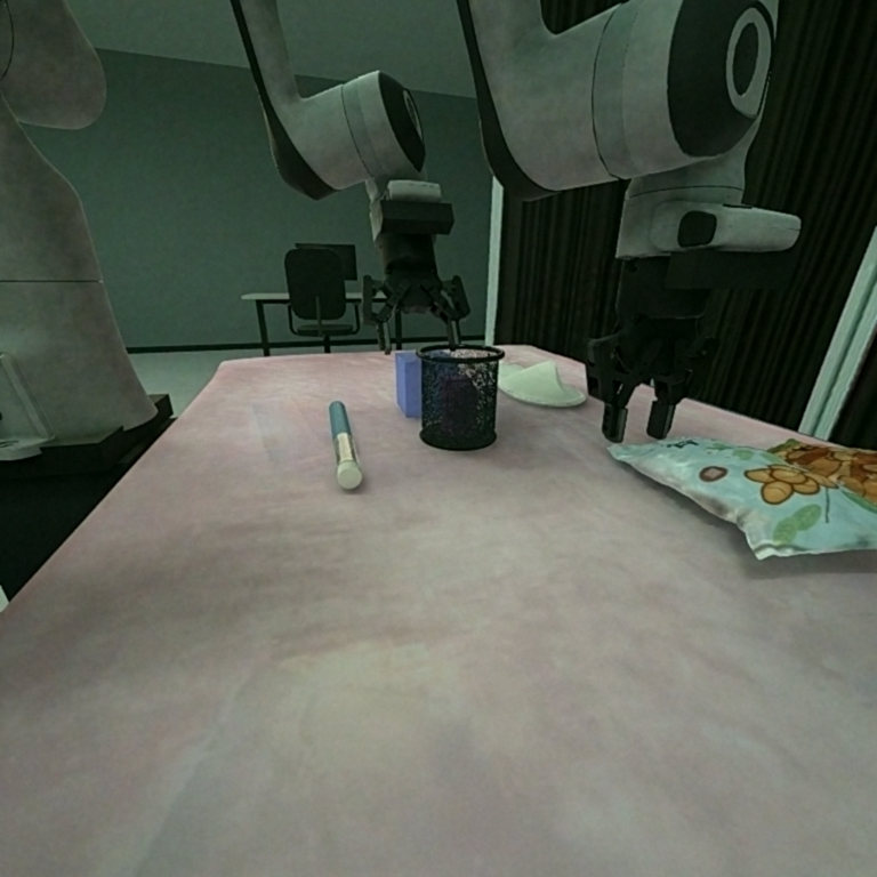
Operator: need width of the black pen holder
No need to be exact.
Robot: 8 cm
Operator: I'm trying to tell which is farther from the camera, the long cylinder seen at 345,437 or the white slipper.
Robot: The white slipper
